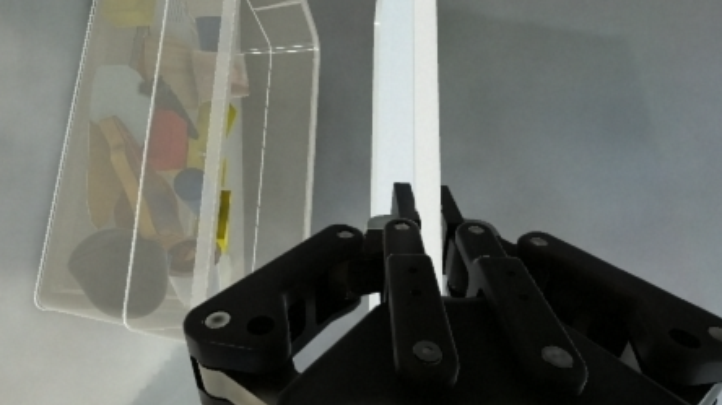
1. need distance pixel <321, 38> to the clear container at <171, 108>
roughly 31.5 cm
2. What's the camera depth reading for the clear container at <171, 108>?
23.2 cm, roughly.
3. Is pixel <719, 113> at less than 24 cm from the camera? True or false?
false
